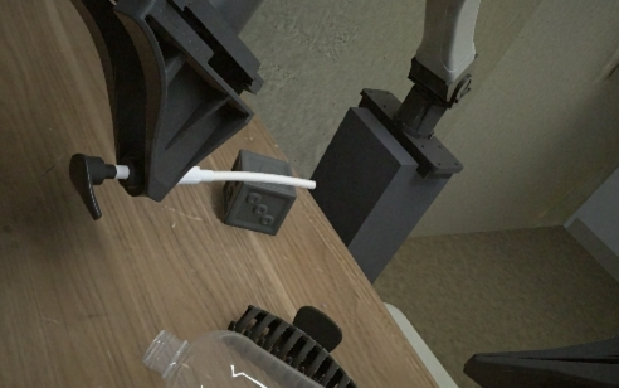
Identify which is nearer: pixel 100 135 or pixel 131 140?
pixel 131 140

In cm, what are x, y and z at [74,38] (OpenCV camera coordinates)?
(-28.1, -18.6, 68.2)

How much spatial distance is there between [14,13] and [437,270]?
183.7 cm

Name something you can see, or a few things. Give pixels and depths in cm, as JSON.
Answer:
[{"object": "black pump nozzle", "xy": [133, 165], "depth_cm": 33.7}]

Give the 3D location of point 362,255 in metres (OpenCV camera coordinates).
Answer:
(0.090, 0.102, 0.946)

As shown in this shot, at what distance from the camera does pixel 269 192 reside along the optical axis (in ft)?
1.716

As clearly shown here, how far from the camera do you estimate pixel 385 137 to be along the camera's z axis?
85.2cm

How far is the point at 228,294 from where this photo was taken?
18.79 inches

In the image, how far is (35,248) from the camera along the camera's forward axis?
42.9 centimetres

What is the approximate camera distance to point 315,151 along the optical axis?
163.9 cm

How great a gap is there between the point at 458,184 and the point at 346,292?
5.685 ft

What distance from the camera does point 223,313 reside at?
45.9 centimetres

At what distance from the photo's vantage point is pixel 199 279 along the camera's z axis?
47.6cm

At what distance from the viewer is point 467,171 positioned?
2145 millimetres

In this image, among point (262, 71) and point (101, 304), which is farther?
point (262, 71)

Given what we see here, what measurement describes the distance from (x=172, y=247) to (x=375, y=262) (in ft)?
1.833

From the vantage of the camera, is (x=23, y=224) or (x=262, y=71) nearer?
(x=23, y=224)

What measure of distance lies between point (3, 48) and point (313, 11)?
80.0cm
